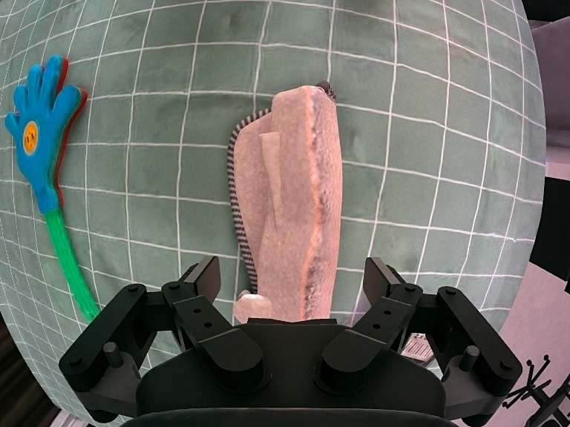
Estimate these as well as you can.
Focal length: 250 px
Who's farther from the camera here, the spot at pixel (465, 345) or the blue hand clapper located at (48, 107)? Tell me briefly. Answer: The blue hand clapper located at (48, 107) is the farther one.
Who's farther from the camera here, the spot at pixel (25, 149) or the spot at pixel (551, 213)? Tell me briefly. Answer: The spot at pixel (551, 213) is the farther one.
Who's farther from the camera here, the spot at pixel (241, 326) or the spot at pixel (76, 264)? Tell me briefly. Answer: The spot at pixel (76, 264) is the farther one.
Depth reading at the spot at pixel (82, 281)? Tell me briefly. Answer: About 18.4 centimeters.
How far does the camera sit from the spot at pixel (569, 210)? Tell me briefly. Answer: About 19.9 centimeters.
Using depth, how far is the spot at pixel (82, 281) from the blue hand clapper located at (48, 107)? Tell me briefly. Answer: The distance is about 16.5 centimeters.
